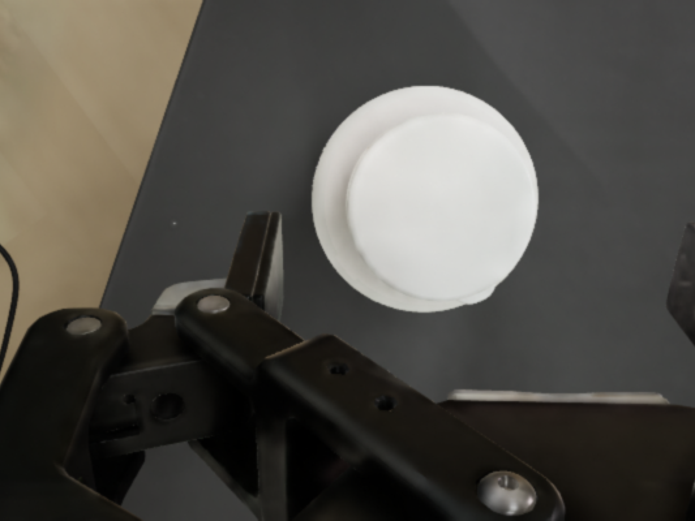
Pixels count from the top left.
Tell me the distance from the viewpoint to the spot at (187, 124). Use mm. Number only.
251
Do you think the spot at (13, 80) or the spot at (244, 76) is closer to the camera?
spot at (244, 76)
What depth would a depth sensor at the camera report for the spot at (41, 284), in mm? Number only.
996
